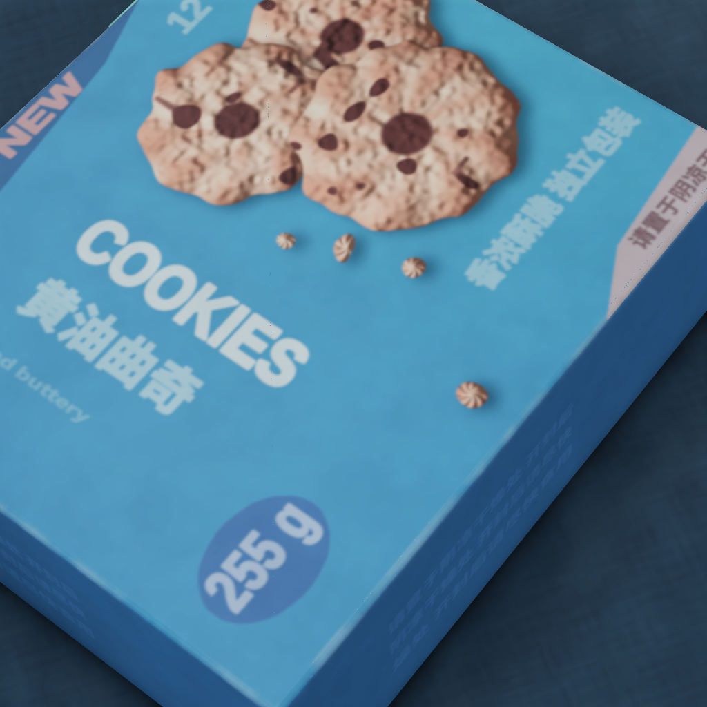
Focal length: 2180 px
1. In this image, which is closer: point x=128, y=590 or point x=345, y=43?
Point x=128, y=590 sits closer.
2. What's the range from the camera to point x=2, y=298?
About 456 millimeters.
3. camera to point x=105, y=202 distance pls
Somewhere near 467 millimeters.
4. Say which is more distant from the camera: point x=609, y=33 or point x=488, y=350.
Point x=609, y=33, I'd say.
